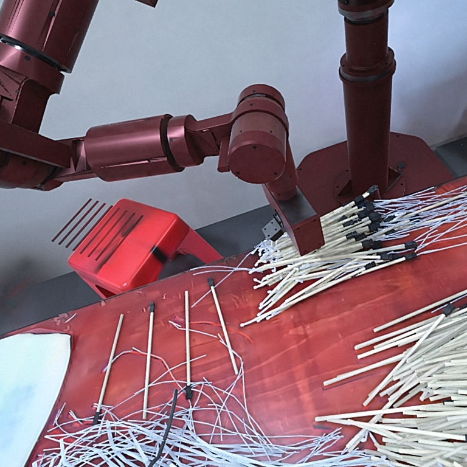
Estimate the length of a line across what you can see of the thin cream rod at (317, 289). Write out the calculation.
Physical span ≈ 22.1 cm
Opposite edges: (264, 315), (375, 263)
Span in pixels = sqrt((375 - 264)^2 + (315 - 263)^2) = 123 px
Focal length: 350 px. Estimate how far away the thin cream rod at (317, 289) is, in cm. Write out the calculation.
Depth = focal length * physical span / span in pixels = 350 * 22.1 / 123 = 62.9 cm
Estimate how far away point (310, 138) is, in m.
1.413
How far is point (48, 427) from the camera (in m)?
0.596
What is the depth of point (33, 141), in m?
0.365
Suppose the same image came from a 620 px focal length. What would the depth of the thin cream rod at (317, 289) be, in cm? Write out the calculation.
Depth = focal length * physical span / span in pixels = 620 * 22.1 / 123 = 111.4 cm
